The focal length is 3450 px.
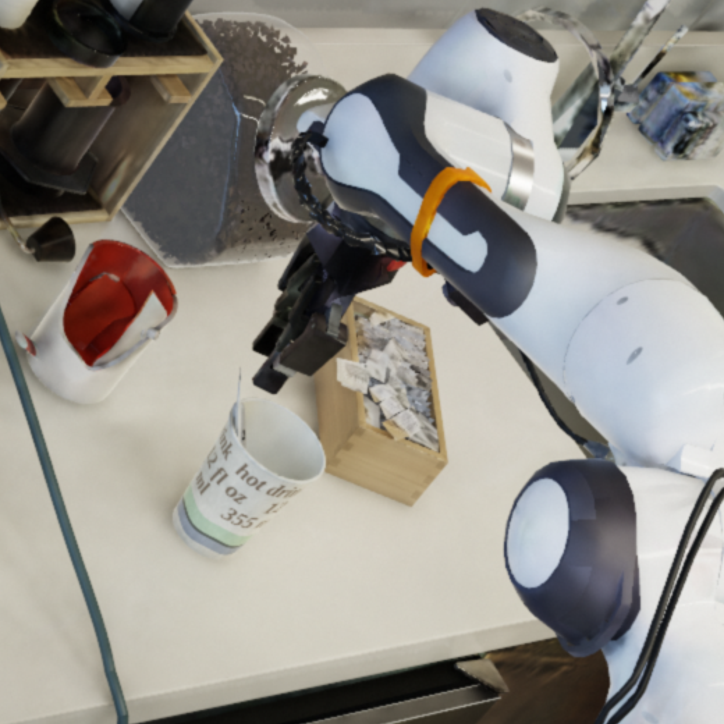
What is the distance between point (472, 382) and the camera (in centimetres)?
316.0

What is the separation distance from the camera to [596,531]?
6.841ft

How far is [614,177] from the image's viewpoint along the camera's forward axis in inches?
141.04

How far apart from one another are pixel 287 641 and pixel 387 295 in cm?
52.6

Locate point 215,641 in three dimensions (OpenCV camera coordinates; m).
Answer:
(-0.115, 0.218, 2.695)

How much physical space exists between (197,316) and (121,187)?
0.130 metres

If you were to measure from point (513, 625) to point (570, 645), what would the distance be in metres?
0.816

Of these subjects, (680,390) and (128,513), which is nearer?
(680,390)

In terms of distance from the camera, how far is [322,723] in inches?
109.64

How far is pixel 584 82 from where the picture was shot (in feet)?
11.479

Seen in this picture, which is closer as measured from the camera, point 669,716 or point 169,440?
point 669,716

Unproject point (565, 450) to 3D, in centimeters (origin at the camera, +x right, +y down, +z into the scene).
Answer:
(18.7, 8.1, 316.8)

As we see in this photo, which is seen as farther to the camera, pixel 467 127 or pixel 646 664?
pixel 467 127

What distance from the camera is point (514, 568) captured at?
2130 millimetres

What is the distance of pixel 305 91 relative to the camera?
2.953 meters

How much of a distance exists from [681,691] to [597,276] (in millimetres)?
303

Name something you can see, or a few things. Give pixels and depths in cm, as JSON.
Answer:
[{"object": "paper cup", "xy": [272, 453], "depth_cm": 277.5}]

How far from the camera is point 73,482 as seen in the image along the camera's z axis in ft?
8.968
